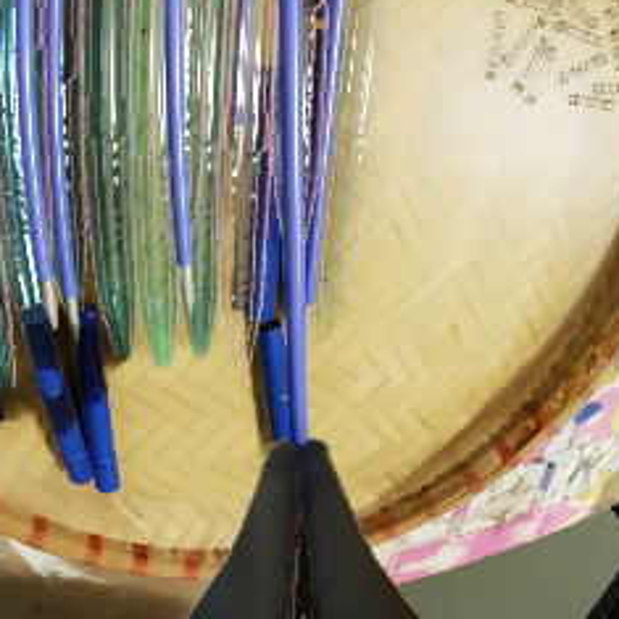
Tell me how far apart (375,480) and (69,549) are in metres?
0.09

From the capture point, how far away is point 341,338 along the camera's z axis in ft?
0.47

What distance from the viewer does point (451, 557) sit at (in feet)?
0.72

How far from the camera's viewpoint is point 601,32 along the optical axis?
121 mm

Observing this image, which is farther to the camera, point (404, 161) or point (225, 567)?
point (404, 161)

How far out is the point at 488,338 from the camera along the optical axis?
158 mm

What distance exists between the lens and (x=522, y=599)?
3.171ft

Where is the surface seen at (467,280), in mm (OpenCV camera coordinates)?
(43, -7, 145)

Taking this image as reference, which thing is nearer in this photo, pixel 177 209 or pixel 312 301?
pixel 177 209

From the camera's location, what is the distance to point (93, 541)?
0.460ft

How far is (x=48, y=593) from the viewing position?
0.560ft

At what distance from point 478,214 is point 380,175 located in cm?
3.1

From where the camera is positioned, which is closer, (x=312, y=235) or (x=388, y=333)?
(x=312, y=235)

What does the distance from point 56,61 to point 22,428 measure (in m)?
0.09

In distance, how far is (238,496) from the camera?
16.1 cm

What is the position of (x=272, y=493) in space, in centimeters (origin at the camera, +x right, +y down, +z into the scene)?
(-0.6, 2.8, 8.1)

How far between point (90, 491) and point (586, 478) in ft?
0.67
